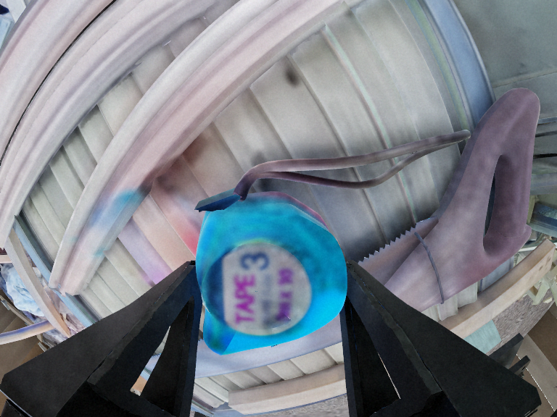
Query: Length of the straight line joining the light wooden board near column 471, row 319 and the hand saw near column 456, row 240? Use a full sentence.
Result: The hand saw near column 456, row 240 lies at a distance from the light wooden board near column 471, row 319 of about 9.5 cm.
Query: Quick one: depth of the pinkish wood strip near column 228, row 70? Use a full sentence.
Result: From the viewpoint of this photo, the pinkish wood strip near column 228, row 70 is 8.6 cm away.
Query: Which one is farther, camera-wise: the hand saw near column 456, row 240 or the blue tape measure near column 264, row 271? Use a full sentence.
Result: Between the hand saw near column 456, row 240 and the blue tape measure near column 264, row 271, the greater distance from the camera belongs to the hand saw.
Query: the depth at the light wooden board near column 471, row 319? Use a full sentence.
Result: The camera sees the light wooden board near column 471, row 319 at a depth of 13.0 cm.
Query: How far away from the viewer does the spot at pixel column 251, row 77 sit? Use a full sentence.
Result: From the lens, the spot at pixel column 251, row 77 is about 9.3 cm away.
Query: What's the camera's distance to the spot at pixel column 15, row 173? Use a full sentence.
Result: The spot at pixel column 15, row 173 sits 9.1 cm from the camera.
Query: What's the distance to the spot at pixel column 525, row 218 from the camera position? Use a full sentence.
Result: From the viewpoint of this photo, the spot at pixel column 525, row 218 is 9.2 cm away.
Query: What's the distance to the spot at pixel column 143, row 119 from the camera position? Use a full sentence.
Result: From the look of it, the spot at pixel column 143, row 119 is 8.9 cm from the camera.
